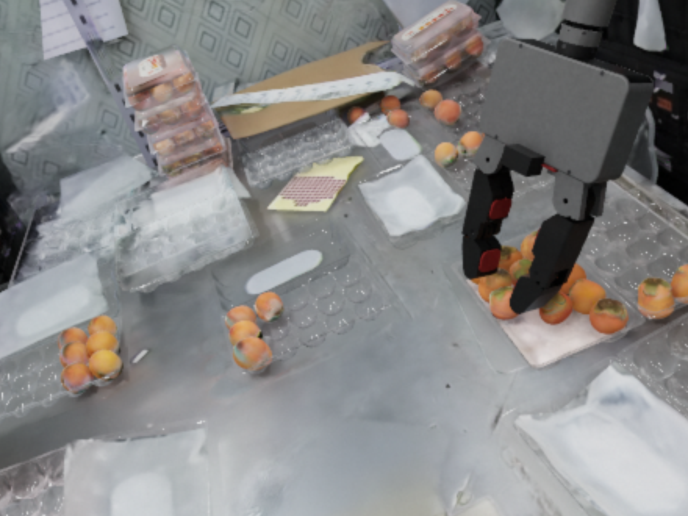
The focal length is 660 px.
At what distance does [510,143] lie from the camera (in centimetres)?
76.2

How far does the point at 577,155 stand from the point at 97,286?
0.836 m

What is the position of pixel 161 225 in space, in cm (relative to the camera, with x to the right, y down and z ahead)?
(-33.5, -6.0, 120.7)

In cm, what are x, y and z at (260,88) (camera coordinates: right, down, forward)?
(-20.2, -40.9, 157.7)

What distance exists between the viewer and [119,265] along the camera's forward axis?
1127 mm

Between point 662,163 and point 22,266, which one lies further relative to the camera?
point 662,163

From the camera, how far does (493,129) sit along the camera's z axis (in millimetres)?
780

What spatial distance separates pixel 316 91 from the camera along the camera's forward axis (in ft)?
4.834

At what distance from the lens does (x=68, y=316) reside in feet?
3.705

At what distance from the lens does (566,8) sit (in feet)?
2.210

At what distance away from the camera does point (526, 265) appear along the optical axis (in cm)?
87.6

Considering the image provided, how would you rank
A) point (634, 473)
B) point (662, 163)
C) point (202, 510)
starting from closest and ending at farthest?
1. point (634, 473)
2. point (202, 510)
3. point (662, 163)

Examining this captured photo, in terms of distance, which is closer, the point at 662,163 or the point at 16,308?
the point at 16,308

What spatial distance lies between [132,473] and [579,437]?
52.0 centimetres

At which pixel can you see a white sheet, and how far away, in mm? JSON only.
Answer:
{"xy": [671, 465], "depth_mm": 638}

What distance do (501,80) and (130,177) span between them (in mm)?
939

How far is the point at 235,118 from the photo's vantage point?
147.2 cm

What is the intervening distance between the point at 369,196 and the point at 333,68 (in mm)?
523
